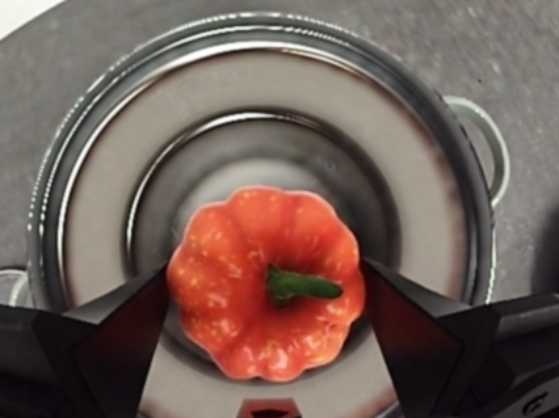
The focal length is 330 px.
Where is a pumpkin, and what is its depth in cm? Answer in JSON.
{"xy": [252, 294], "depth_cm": 11.0}
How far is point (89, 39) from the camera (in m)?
0.293
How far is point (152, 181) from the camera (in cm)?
22.8
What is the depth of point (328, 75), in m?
0.168
